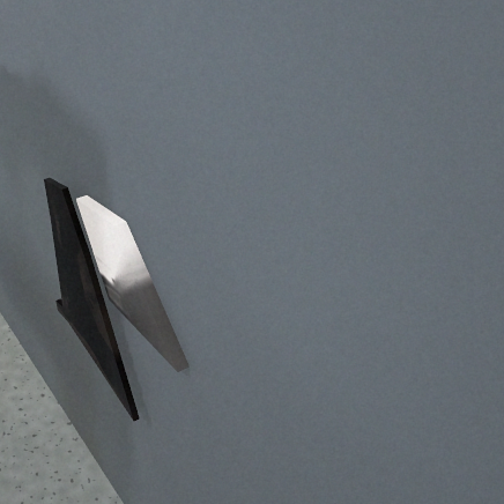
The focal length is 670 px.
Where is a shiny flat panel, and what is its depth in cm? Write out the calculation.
Pixel: (123, 272)
Endpoints: (89, 196), (157, 351)
Span in the image = √((157 − 89)² + (351 − 196)²) = 169 px
True span ≈ 26.9 cm
Depth = focal length × true span / span in the image = 670 × 26.9 / 169 = 106.6 cm
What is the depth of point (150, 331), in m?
0.99
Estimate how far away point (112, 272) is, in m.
1.05
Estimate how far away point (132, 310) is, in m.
1.03
